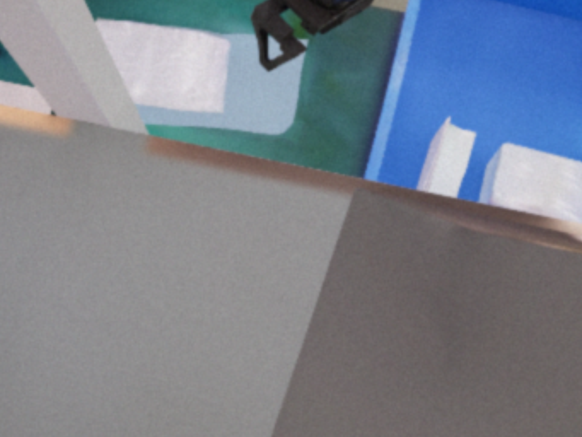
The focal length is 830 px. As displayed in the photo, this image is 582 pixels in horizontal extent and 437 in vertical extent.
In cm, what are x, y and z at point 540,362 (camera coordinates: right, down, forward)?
(16.4, 9.5, 54.2)

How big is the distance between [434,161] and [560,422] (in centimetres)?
58.3

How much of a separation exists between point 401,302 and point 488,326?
2.35 inches

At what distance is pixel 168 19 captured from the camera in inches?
48.78

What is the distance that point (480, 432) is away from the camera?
529 mm

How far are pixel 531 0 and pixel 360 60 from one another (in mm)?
270

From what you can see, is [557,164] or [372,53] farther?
[372,53]

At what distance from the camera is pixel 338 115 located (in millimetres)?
1204

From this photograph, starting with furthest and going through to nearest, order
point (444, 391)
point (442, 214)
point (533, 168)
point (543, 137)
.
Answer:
point (543, 137), point (533, 168), point (442, 214), point (444, 391)

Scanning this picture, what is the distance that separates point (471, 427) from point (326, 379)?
0.099m

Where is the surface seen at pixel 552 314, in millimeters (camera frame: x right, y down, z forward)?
(174, 64, 550)

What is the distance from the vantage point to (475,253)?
56.1 cm

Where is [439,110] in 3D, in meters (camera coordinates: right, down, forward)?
(0.216, -0.158, 1.203)

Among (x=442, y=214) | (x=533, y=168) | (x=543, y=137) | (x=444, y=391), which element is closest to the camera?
(x=444, y=391)

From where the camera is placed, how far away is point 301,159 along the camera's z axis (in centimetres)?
118.8

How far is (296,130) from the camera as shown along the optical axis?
1198mm

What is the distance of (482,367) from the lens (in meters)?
0.540

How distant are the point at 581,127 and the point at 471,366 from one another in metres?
0.759

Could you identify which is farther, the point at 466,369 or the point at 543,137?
the point at 543,137

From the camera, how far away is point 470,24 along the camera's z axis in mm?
1236

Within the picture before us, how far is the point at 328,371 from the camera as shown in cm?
55.9

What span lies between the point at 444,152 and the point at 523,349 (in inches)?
22.25
